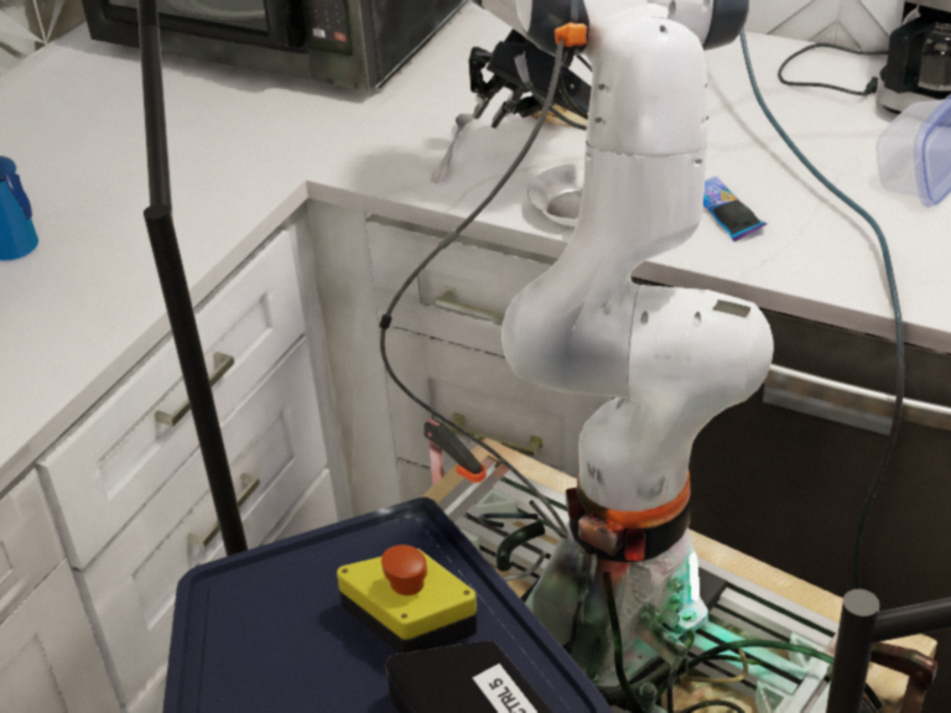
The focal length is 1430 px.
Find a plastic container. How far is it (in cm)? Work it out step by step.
Location: (949, 133)
Opposite edges: (944, 99), (944, 199)
Size in the image = 199 - 99 = 100 px
True size ≈ 12.8 cm
Distance = focal length × true size / size in the image = 1430 × 12.8 / 100 = 183.0 cm
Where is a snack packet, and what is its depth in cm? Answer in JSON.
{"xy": [716, 201], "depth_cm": 186.7}
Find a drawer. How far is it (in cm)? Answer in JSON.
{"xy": [139, 452], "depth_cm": 184.1}
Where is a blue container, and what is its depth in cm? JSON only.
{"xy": [1, 220], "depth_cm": 185.1}
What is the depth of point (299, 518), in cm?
224.9
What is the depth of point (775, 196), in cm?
188.9
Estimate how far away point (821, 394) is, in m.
1.75
